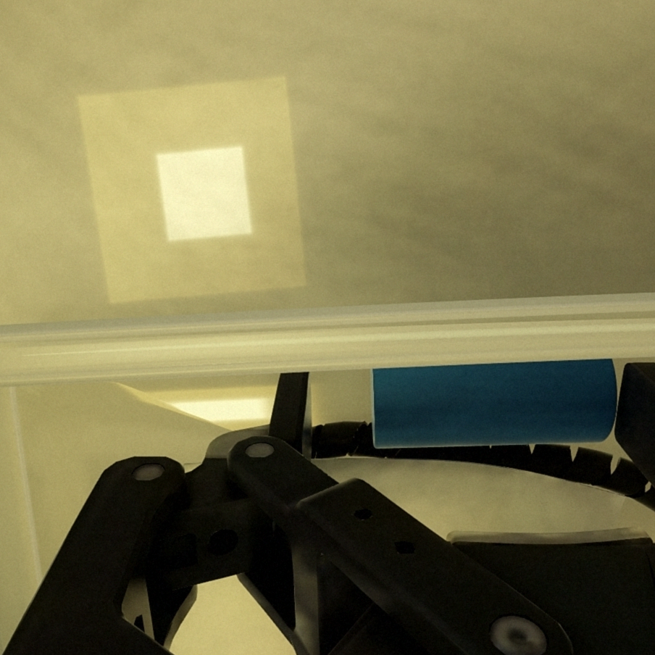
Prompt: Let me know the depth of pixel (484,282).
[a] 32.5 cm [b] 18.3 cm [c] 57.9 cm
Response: b

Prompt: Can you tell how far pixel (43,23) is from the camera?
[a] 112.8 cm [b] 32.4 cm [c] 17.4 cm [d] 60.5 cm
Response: c

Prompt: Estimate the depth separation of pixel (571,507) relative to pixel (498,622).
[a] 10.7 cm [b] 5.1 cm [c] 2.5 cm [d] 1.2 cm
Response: a

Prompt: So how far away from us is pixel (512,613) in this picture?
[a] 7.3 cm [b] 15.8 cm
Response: a

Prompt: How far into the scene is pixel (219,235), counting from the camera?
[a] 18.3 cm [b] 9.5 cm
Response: a

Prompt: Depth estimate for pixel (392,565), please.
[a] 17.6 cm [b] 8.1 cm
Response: b

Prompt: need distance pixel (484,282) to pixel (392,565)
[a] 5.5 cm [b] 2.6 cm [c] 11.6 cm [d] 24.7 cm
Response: c

